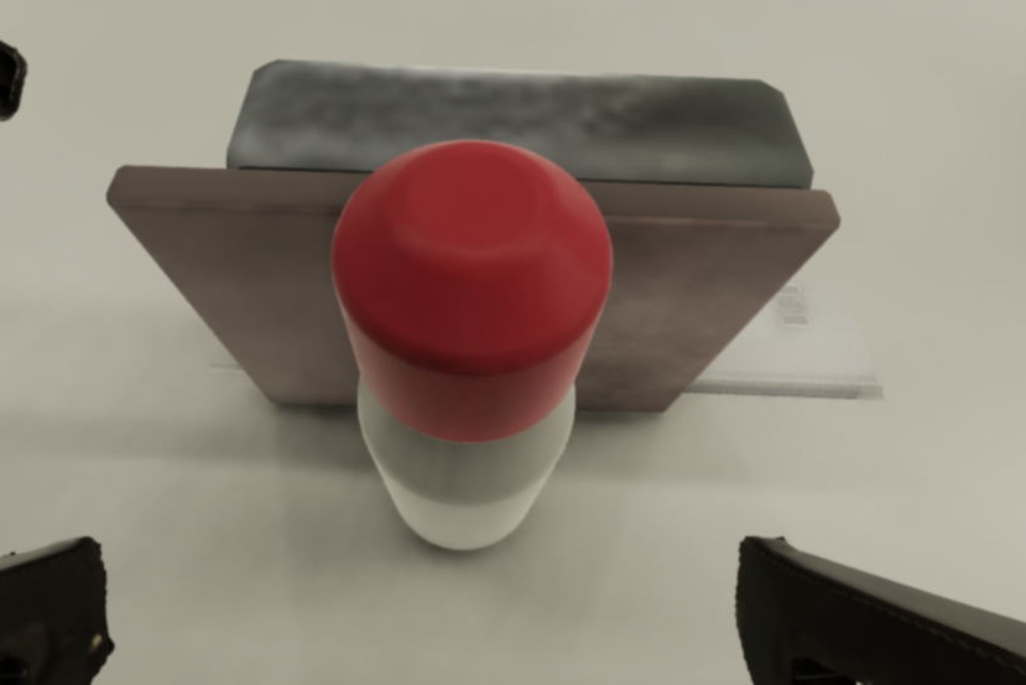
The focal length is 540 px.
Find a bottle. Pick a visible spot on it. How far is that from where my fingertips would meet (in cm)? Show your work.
Where the fingertips would meet: pixel (422, 584), depth ~ 7.1 cm
Bottle: pixel (479, 361), depth ~ 8.0 cm
Forward = object depth - fingertip depth = 8.0 - 7.1 = 0.9 cm
Right of the fingertips ~ 0.7 cm
Down from the fingertips ~ -2.9 cm
Total distance = sqrt(forward**2 + right**2 + down**2) = sqrt(0.9**2 + 0.7**2 + (-2.9)**2) = 3.1 cm
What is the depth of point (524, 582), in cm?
20.8
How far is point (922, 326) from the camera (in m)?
0.272
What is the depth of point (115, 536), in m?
0.211
